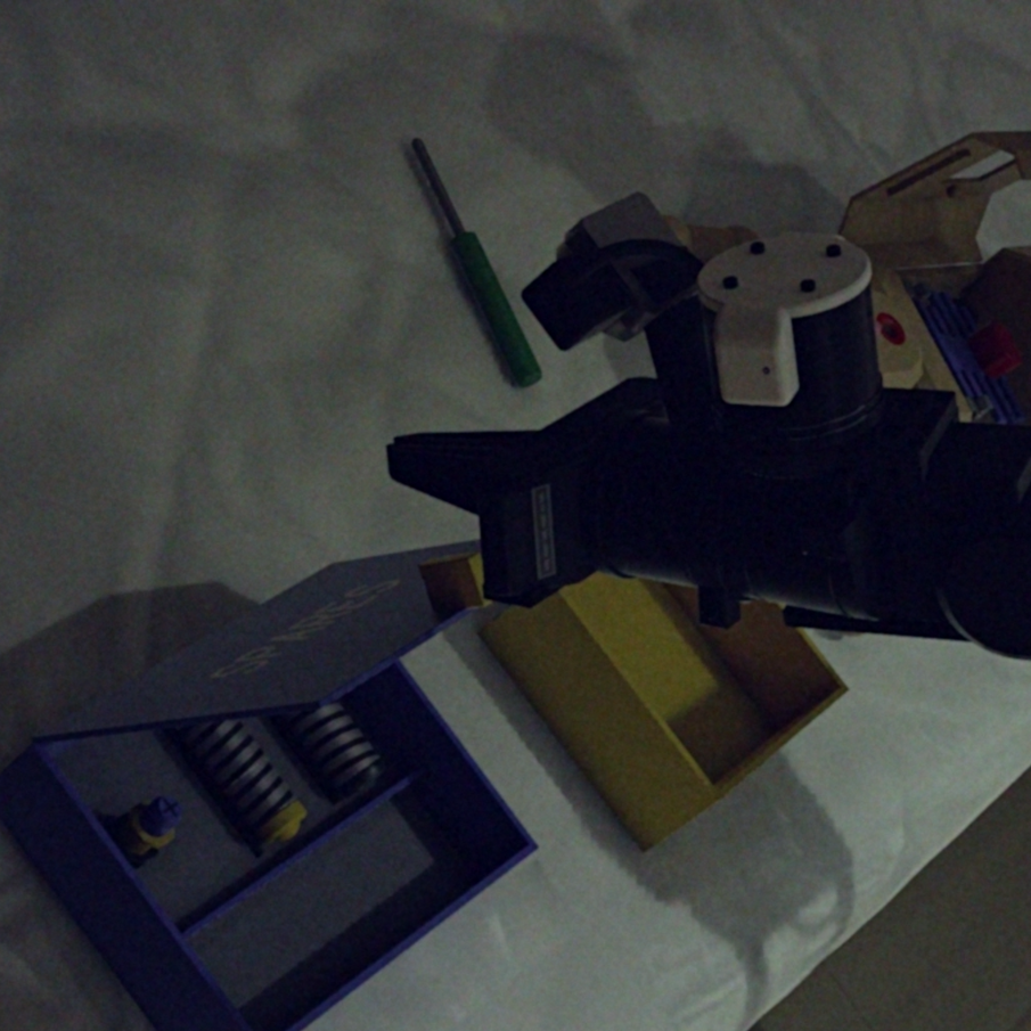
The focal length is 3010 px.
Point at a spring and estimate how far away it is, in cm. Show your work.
Location: (228, 764)
Endpoints: (222, 790), (267, 757)
Span in the image = √((267 - 222)² + (790 - 757)²) = 56 px
True span ≈ 2.3 cm
Distance from the camera = focal length × true span / span in the image = 3010 × 2.3 / 56 = 123.6 cm
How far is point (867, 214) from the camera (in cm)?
165.0
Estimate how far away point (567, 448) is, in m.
1.053
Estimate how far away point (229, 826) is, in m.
1.241
